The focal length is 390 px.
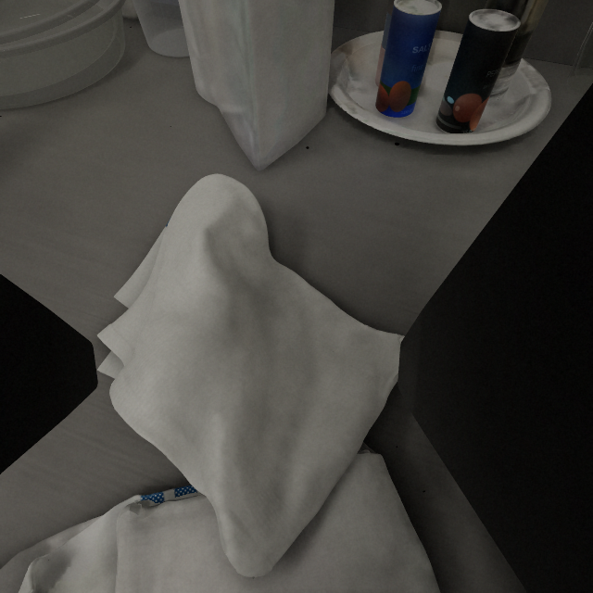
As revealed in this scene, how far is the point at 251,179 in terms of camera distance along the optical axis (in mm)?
339

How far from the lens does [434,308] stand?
7.2cm

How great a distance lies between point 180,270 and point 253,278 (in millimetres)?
50

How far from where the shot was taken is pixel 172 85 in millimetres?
424

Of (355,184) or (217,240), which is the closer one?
(217,240)

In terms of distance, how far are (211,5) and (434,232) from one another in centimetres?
24.3

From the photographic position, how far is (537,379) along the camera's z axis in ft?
0.144

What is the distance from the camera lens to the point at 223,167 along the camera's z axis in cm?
34.8

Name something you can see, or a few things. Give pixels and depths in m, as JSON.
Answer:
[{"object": "dark pepper can", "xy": [490, 37], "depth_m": 0.306}, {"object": "blue salt can", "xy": [413, 44], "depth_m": 0.334}, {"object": "white cloth", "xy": [252, 398], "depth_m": 0.177}]

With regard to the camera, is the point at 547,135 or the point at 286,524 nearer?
the point at 286,524

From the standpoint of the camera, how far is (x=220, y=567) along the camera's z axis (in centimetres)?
16.6

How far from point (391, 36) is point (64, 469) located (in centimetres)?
40.1

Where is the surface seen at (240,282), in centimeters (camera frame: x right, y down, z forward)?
(-3.3, -0.9, 23.4)

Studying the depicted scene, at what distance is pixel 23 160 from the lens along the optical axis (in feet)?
1.148

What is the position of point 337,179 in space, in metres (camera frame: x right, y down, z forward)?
(0.036, -0.102, 0.340)

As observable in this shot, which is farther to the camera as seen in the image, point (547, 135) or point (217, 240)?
point (547, 135)

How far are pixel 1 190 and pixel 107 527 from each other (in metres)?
0.290

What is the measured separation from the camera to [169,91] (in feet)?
1.370
